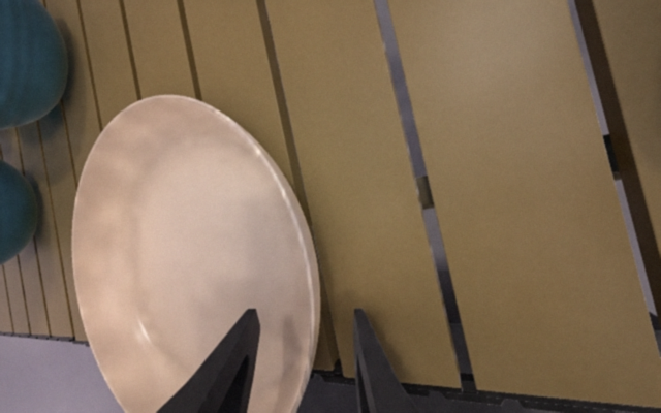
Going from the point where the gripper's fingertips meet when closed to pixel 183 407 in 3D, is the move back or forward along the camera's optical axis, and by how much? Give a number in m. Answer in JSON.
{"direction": "back", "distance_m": 0.043}

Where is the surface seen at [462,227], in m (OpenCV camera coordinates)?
(0.049, 0.008, 0.093)

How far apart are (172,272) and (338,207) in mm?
125

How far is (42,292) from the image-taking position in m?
0.27

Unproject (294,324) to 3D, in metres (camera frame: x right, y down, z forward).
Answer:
(-0.018, 0.059, 0.125)

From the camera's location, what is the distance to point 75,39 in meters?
0.21

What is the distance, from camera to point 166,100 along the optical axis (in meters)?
0.12

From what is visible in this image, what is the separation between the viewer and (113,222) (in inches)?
6.94

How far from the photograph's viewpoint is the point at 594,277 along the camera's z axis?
0.257 ft

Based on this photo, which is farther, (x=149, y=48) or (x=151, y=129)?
(x=149, y=48)

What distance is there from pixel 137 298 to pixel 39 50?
19.2 centimetres

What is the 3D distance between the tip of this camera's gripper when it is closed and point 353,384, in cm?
4.7

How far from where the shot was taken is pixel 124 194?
0.566ft

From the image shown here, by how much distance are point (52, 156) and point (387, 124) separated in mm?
315

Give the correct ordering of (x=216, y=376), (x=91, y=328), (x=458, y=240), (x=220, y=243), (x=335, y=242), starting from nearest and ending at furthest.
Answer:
(x=216, y=376) < (x=458, y=240) < (x=335, y=242) < (x=220, y=243) < (x=91, y=328)

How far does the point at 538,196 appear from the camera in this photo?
8.3cm

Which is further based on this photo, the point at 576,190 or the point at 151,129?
the point at 151,129

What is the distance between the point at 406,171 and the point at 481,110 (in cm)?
3.3

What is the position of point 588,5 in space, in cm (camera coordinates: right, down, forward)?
(7.9, -6.2, 7.7)

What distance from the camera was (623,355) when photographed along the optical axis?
7.7 cm

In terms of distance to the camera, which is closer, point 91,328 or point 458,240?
point 458,240

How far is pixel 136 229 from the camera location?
180 millimetres

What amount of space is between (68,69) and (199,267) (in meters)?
0.22

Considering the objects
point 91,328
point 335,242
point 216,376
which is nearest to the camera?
point 216,376

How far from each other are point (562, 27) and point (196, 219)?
0.18m

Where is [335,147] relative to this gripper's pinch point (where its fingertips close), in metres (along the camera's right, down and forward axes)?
(0.012, -0.071, 0.013)

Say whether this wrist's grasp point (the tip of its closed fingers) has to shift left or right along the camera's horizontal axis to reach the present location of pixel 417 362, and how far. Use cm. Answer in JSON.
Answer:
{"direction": "right", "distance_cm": 4.5}
